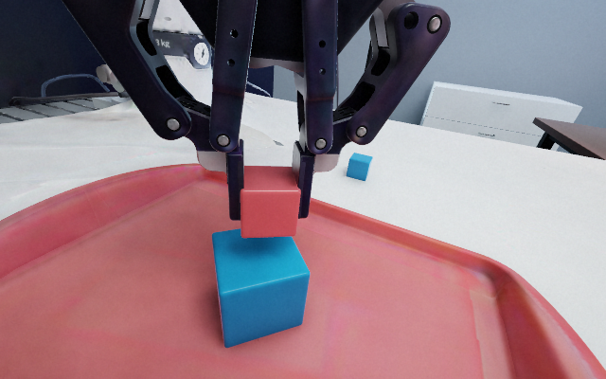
Operator: Range to the small blue block seen at (364, 165)? Round it. Say it as you would aloud.
Robot: thirty-six centimetres
Operator: Distance to the small red block seen at (258, 214) exceeds distance to the spot at pixel (115, 2) by how much? Round it. Say it as you would aloud.
Robot: five centimetres
Operator: The small red block seen at (258, 214) and the small blue block seen at (364, 165): distance? Round it. Say it as you would aloud.
Robot: twenty-six centimetres
Operator: Of the spot at pixel (4, 230) and the spot at pixel (388, 24), which lies nearer to the camera?
Robot: the spot at pixel (388, 24)
